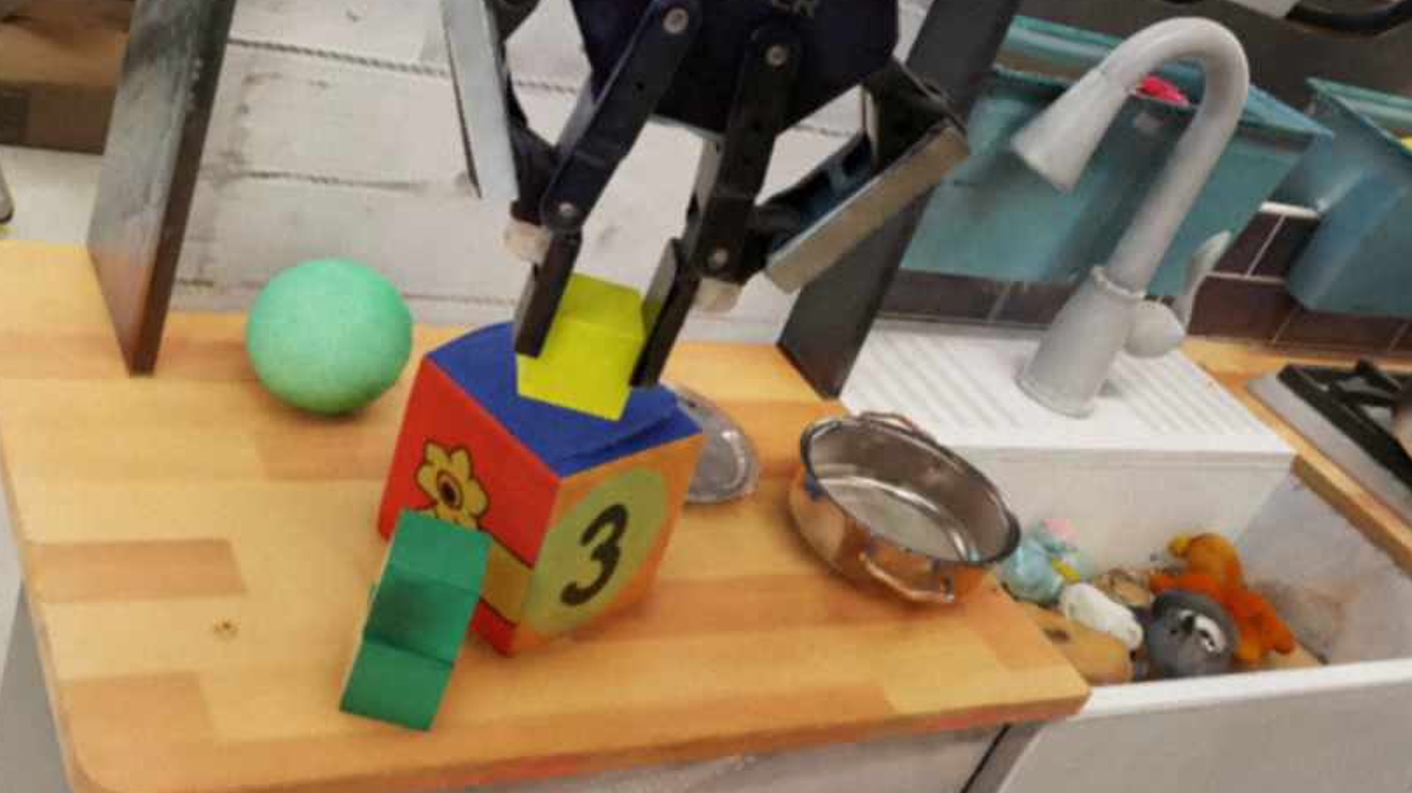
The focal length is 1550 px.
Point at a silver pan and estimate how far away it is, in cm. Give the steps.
Position in the image: (869, 503)
Opposite edges: (800, 439), (985, 576)
Size in pixels = sqrt((985 - 800)**2 + (576 - 439)**2) = 230 px
Actual size ~ 9.4 cm
Distance = focal length * actual size / size in pixels = 1550 * 9.4 / 230 = 63.3 cm
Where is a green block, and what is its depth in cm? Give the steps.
Position in the image: (422, 580)
Opposite edges: (409, 649), (448, 522)
Size in pixels = sqrt((448 - 409)**2 + (649 - 522)**2) = 133 px
Actual size ~ 4.0 cm
Distance = focal length * actual size / size in pixels = 1550 * 4.0 / 133 = 46.6 cm
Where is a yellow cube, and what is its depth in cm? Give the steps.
Position in the image: (596, 378)
Opposite edges: (564, 406), (599, 279)
Size in pixels = sqrt((599 - 564)**2 + (406 - 279)**2) = 132 px
Actual size ~ 3.8 cm
Distance = focal length * actual size / size in pixels = 1550 * 3.8 / 132 = 44.6 cm
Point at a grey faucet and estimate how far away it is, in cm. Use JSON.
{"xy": [1089, 116], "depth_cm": 73.2}
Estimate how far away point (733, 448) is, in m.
0.691
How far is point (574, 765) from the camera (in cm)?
50.4
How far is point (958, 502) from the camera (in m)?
0.689
